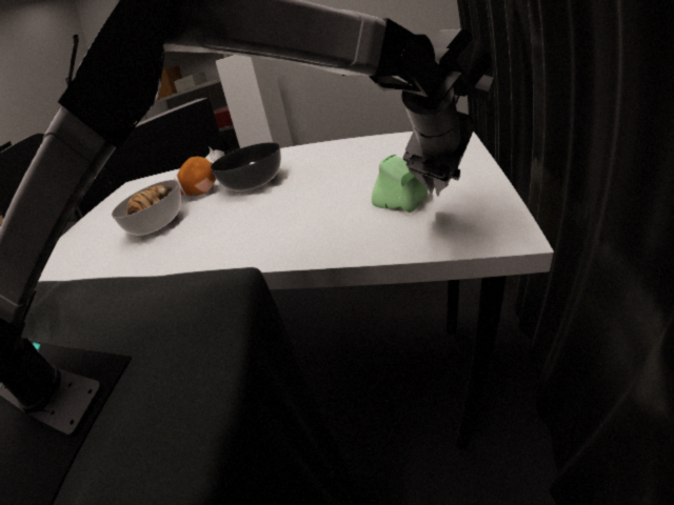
| d(the grey bowl at column 153, row 213, the point at column 241, row 443) (millimetres) | 545 |
| viewer distance to the black bowl at column 231, row 164 (millimetres) | 828 |
| the round orange-brown toy at column 192, row 177 vs the point at column 272, row 214 farther | round orange-brown toy at column 192, row 177 |
